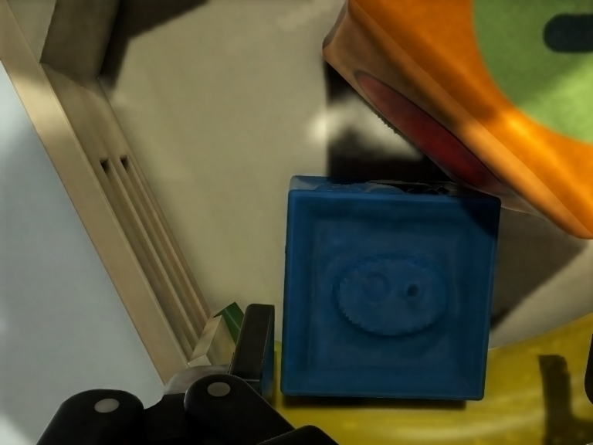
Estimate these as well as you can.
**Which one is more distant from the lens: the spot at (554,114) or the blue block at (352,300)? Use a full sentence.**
In terms of distance to the camera, between the spot at (554,114) and the blue block at (352,300) the larger belongs to the blue block at (352,300).

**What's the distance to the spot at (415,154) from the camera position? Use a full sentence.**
Looking through the camera, the spot at (415,154) is about 21.2 cm away.

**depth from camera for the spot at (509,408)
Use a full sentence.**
Relative to the camera, the spot at (509,408) sits at a depth of 18.8 cm.

